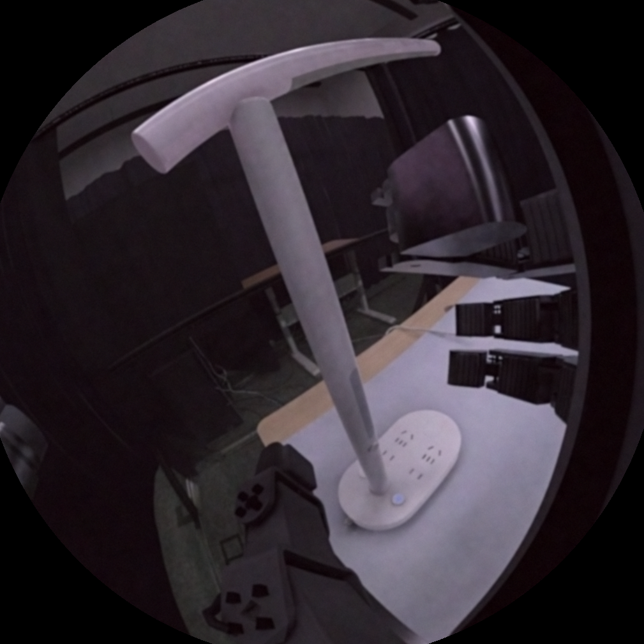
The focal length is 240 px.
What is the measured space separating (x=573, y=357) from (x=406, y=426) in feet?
0.799

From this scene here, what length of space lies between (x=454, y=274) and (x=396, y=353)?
1.445ft

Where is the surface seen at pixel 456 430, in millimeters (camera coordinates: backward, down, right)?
(-240, 136, 168)

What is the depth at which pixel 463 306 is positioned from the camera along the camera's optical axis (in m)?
0.137

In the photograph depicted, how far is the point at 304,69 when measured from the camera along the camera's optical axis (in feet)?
0.224

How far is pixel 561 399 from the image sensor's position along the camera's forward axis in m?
0.056

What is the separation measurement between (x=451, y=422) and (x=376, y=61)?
383mm

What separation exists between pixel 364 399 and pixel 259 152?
0.140 m

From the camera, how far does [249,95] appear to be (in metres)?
0.063

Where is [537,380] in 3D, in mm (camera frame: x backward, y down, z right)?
(-79, 29, 107)

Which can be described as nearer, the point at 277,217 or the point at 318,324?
the point at 277,217

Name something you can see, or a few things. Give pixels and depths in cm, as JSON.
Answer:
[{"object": "white desk lamp", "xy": [244, 104], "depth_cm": 6.2}]

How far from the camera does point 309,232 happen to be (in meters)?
0.093

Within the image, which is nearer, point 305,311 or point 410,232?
point 410,232

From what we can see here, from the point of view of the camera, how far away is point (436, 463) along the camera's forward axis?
214 millimetres

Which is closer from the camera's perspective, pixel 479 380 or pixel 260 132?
pixel 260 132

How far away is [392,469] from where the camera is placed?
0.228m

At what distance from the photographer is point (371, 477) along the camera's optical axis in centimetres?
18.2
